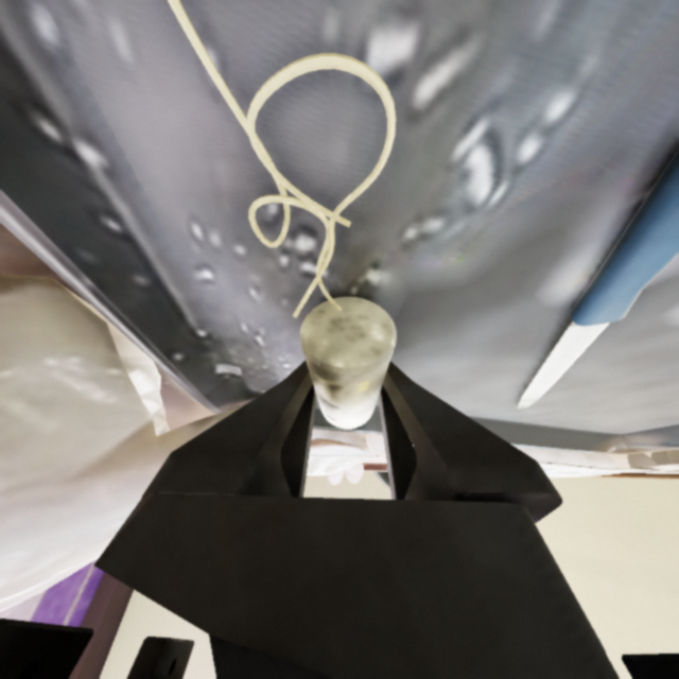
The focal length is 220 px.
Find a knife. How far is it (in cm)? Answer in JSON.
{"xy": [616, 297], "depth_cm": 7.1}
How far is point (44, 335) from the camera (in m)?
0.085
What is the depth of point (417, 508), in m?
0.037
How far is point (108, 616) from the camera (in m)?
1.066
